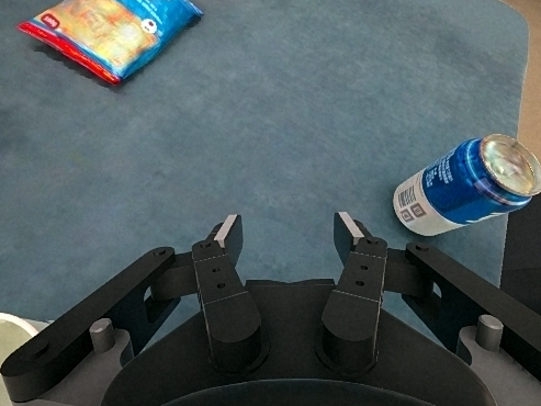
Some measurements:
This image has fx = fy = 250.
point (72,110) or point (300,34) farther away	Point (300,34).
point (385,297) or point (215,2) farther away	Point (215,2).
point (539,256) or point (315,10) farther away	Point (315,10).
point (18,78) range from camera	274 mm.
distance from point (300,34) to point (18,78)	362 mm.
